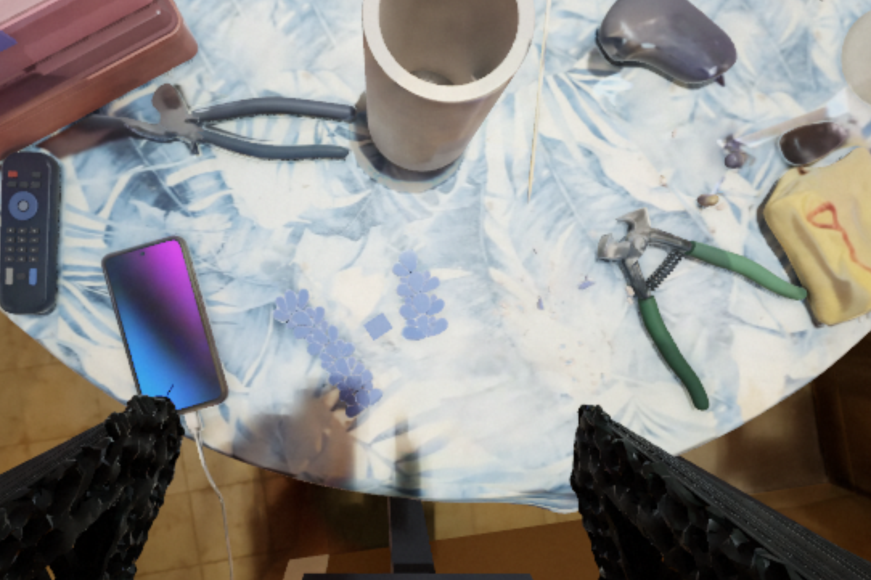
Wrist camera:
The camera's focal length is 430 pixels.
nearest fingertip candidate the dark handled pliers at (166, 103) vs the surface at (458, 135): The surface at (458, 135)
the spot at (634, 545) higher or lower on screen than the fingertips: Lower
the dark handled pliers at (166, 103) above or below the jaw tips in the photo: Above
